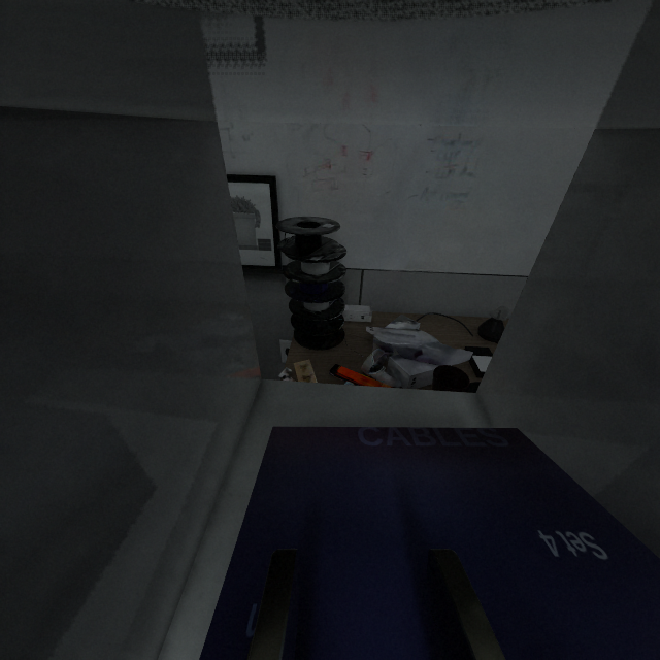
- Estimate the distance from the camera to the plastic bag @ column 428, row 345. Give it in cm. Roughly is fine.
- about 93cm
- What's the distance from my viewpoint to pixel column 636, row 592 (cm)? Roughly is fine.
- about 11cm
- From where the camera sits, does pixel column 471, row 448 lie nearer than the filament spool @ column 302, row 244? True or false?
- true
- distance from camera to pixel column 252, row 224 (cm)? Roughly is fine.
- about 106cm
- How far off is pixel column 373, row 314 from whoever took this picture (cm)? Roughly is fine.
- about 125cm
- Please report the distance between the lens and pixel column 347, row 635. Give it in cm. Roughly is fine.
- about 9cm
